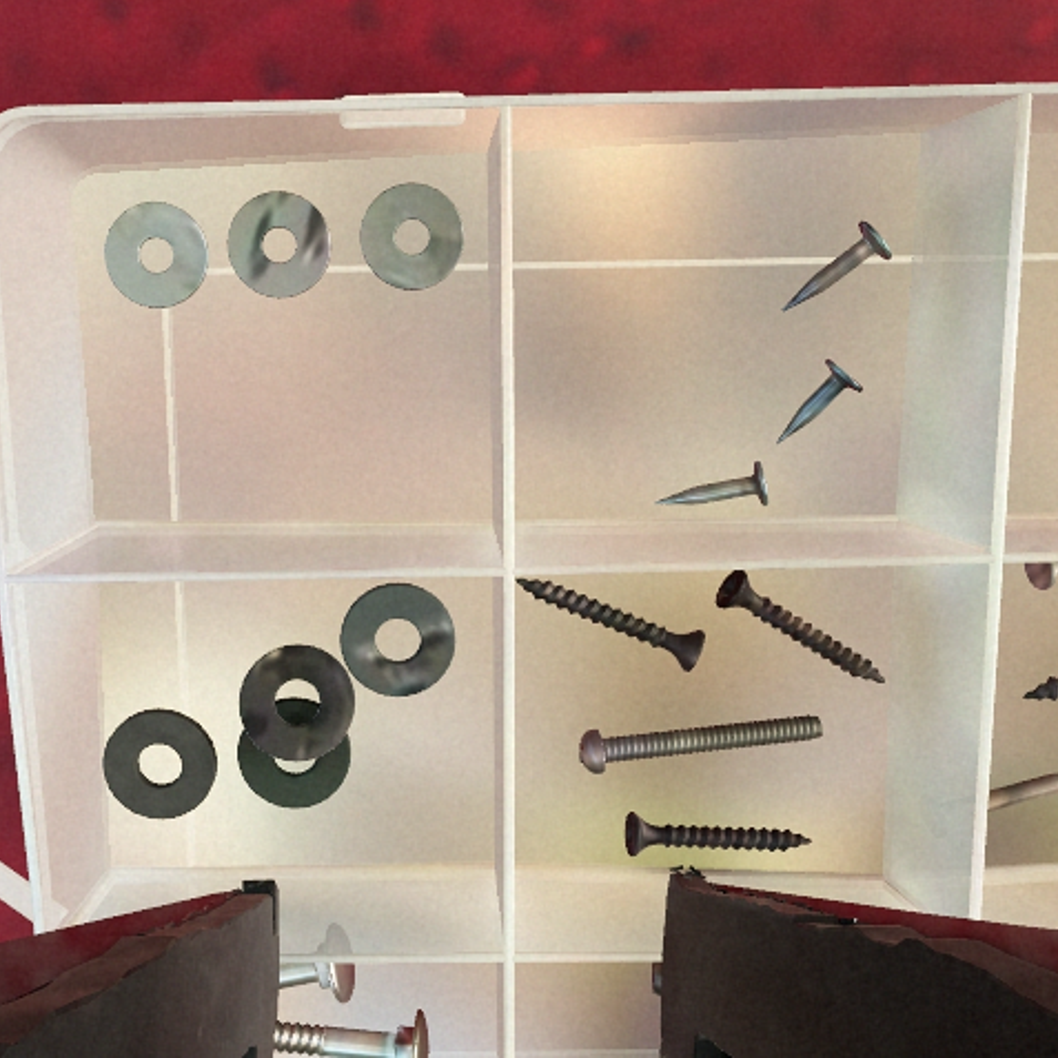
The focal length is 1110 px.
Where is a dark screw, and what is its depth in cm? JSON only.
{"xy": [761, 606], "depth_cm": 15.4}
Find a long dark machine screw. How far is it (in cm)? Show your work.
Location: (746, 735)
Opposite edges: (578, 753), (822, 735)
Apparent size = √((822 − 578)² + (753 − 735)²) = 245 px
Real size ≈ 3.5 cm
Depth = focal length × real size / apparent size = 1110 × 3.5 / 245 = 15.9 cm
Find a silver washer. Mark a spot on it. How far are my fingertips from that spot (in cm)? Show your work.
Where the fingertips would meet: pixel (468, 958), depth ≈ 9.0 cm
Silver washer: pixel (123, 256), depth ≈ 15.0 cm
Forward = object depth − fingertip depth = 15.0 − 9.0 = 6.0 cm
Right of the fingertips ≈ -4.4 cm
Down from the fingertips ≈ -7.2 cm
Total distance = √(forward² + right² + down²) = √(6.0² + (-4.4)² + (-7.2)²) = 10.4 cm
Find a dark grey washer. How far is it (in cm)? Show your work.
Location: (429, 653)
Opposite edges: (339, 639), (456, 639)
Apparent size = 456 − 339 = 117 px
Real size ≈ 1.7 cm
Depth = focal length × real size / apparent size = 1110 × 1.7 / 117 = 16.1 cm
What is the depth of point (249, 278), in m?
0.15
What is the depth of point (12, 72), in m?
0.15
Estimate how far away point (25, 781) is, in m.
0.14
